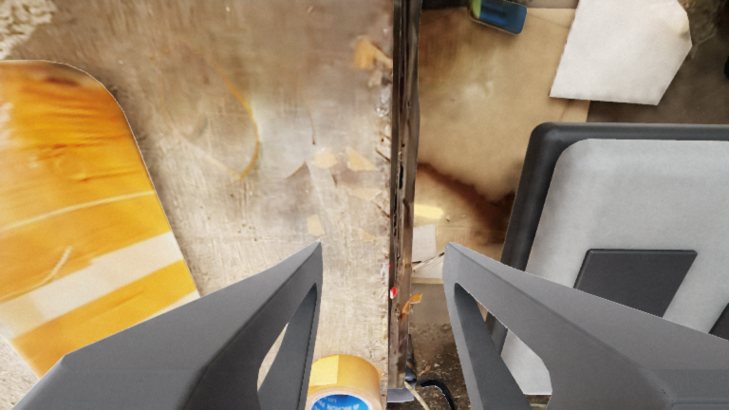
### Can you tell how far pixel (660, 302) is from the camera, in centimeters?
~47.2 cm

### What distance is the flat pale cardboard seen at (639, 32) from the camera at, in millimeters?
~492 mm

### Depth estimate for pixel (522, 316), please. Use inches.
~2.4 in

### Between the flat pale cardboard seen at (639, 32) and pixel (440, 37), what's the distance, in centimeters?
~30.2 cm

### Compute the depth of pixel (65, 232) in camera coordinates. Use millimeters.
~256 mm

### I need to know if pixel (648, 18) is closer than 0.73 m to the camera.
yes

